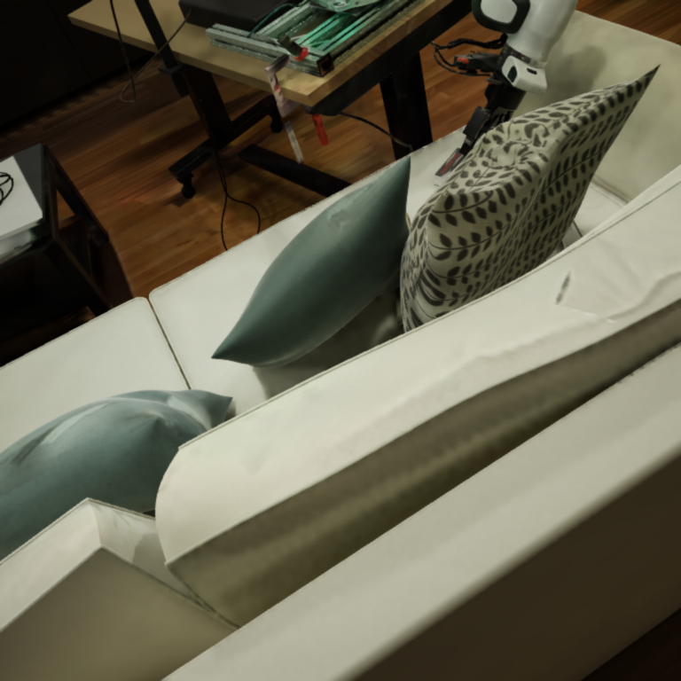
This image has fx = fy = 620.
the blue pillow near <324, 259> depth from viewpoint (centimetres): 89.9
the leaf patterned pillow near <457, 235> → the blue pillow near <324, 259> length (centimetres): 22.3
the leaf patterned pillow near <457, 235> vs the point at <567, 5> nearer camera: leaf patterned pillow near <457, 235>
